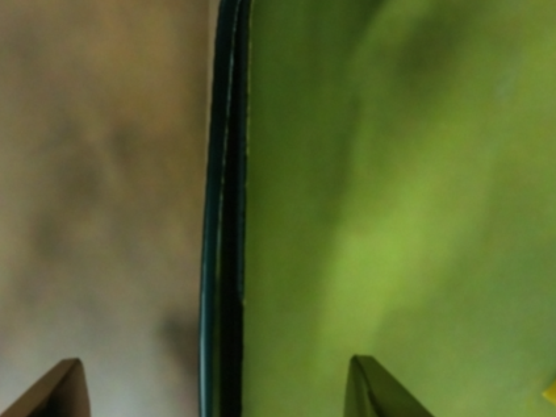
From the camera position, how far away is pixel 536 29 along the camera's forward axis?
0.10 metres

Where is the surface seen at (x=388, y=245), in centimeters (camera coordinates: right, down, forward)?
(2.0, 0.7, 11.6)

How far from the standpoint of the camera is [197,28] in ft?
0.32

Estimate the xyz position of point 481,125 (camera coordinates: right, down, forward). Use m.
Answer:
(0.035, -0.014, 0.110)

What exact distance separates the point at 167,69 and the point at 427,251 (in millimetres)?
59

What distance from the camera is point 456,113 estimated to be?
10.7 centimetres

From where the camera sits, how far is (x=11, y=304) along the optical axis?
0.363ft

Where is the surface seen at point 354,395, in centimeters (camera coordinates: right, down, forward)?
(1.1, 2.7, 9.3)

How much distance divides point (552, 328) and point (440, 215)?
45 mm

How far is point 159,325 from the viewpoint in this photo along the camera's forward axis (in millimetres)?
123

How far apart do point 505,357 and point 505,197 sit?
0.04m

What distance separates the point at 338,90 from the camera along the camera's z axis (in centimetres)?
9.8

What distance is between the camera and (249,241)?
0.348 ft

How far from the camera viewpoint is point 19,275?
0.11 metres

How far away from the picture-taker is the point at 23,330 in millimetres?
114
